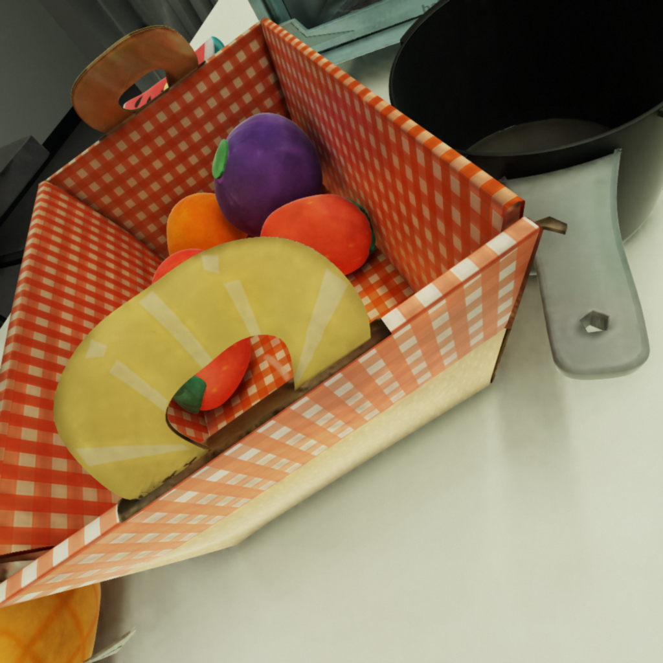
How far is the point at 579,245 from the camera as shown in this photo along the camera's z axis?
138 mm

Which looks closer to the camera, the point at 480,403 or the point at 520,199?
the point at 520,199

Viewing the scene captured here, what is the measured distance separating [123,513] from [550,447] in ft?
0.48

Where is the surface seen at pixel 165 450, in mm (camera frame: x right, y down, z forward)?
(-41, 30, 115)

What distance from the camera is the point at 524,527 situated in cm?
16.5

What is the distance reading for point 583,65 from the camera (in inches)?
8.80

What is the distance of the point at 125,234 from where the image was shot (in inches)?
12.62

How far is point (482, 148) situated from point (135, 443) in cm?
23.8

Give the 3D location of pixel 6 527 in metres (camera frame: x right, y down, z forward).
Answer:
(-0.097, 0.059, 0.138)

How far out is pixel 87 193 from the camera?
12.10 inches

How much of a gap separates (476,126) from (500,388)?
0.15 meters

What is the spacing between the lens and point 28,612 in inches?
6.51

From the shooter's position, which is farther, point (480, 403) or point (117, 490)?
point (480, 403)

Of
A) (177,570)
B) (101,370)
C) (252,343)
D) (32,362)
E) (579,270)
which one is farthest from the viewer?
(252,343)

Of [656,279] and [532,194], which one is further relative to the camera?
[656,279]

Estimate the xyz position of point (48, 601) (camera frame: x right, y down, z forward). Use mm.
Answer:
(-106, 101, 173)

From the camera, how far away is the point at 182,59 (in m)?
0.28

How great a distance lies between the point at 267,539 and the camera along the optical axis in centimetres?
20.5

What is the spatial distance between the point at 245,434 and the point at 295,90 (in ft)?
0.76

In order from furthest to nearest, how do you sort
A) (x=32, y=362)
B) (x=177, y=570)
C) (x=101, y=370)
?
(x=177, y=570) > (x=32, y=362) > (x=101, y=370)

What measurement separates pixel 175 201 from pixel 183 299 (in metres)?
0.24

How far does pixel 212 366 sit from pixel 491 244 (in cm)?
14.8

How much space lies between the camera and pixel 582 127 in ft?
0.80
